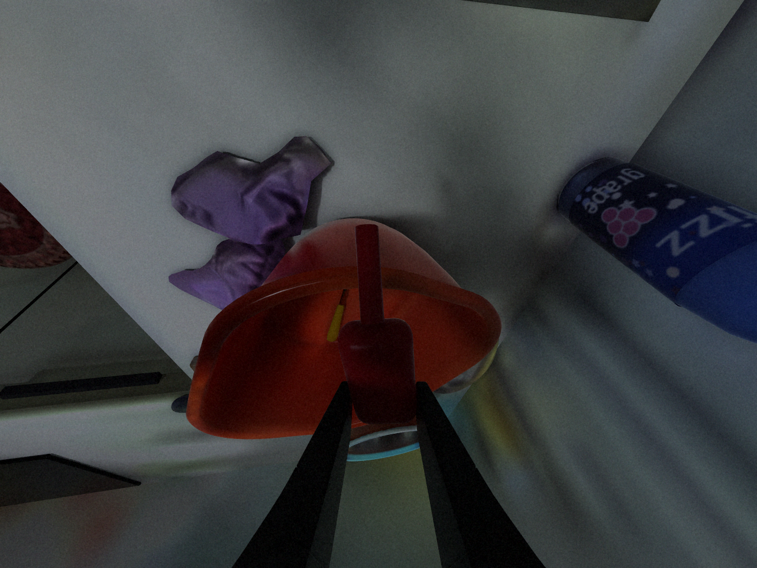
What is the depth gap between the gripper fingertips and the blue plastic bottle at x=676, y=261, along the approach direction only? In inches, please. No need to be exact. 3
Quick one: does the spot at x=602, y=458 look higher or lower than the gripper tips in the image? lower
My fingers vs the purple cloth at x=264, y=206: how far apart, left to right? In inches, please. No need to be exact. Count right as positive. -4
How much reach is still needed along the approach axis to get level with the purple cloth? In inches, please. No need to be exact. 6
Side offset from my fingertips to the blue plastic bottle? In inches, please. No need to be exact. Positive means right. 8
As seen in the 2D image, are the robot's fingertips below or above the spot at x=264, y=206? below
